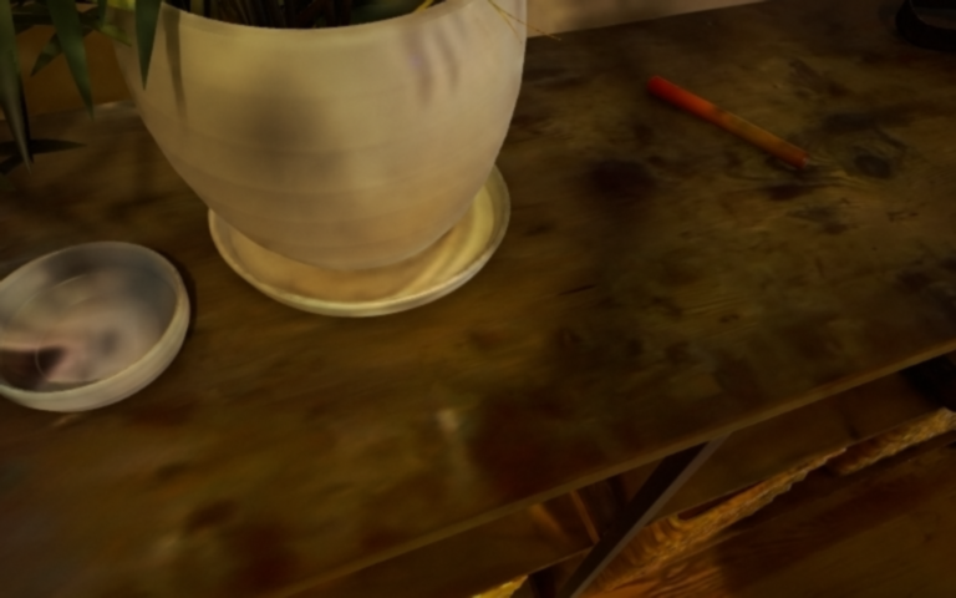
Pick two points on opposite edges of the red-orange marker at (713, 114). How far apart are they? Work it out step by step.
Real size: about 12.7 cm
Endpoints: (648, 81), (807, 163)
Size in the image = sqrt((807 - 648)^2 + (163 - 81)^2) = 179 px
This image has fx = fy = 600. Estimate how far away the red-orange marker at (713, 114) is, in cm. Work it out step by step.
Distance = focal length * real size / size in the image = 600 * 12.7 / 179 = 42.6 cm
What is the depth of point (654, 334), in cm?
33.0
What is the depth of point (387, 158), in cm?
22.7
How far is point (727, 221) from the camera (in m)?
0.385
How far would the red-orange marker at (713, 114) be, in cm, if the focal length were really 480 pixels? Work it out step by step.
Distance = focal length * real size / size in the image = 480 * 12.7 / 179 = 34.1 cm
